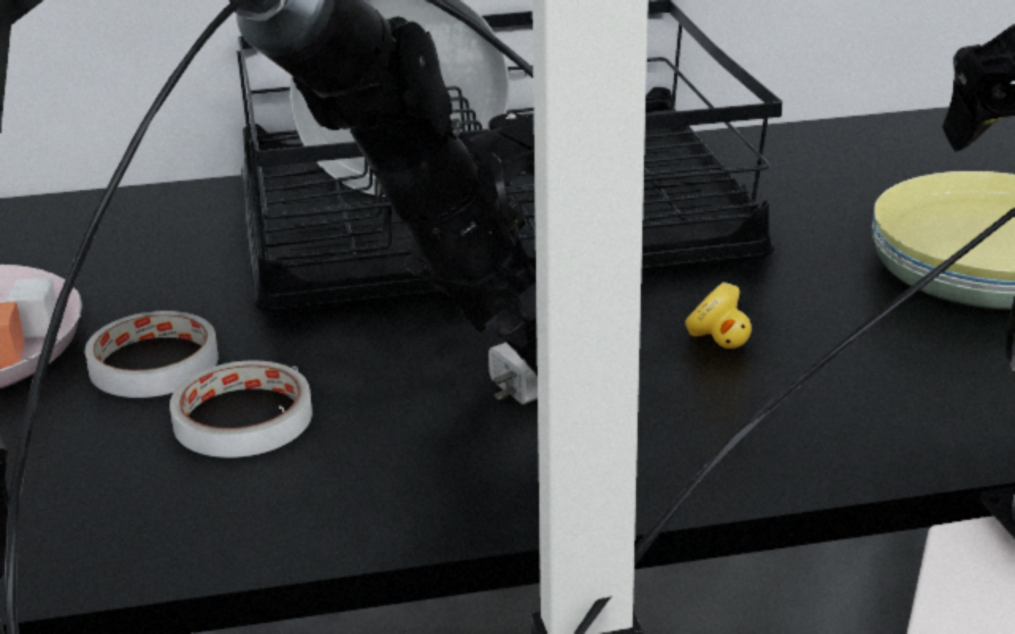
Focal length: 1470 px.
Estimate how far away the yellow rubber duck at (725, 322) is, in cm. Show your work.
Physical span ≈ 4.1 cm
Edge pixels: (704, 301), (745, 342)
Span in the image = √((745 − 704)² + (342 − 301)²) = 58 px
Distance = focal length × physical span ÷ span in the image = 1470 × 4.1 ÷ 58 = 103.9 cm
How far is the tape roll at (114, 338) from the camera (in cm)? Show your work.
Physical span ≈ 8.9 cm
Edge pixels: (87, 363), (217, 345)
Span in the image = √((217 − 87)² + (363 − 345)²) = 131 px
Distance = focal length × physical span ÷ span in the image = 1470 × 8.9 ÷ 131 = 99.9 cm
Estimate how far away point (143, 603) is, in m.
0.817
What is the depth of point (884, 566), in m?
1.774
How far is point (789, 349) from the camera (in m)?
1.045
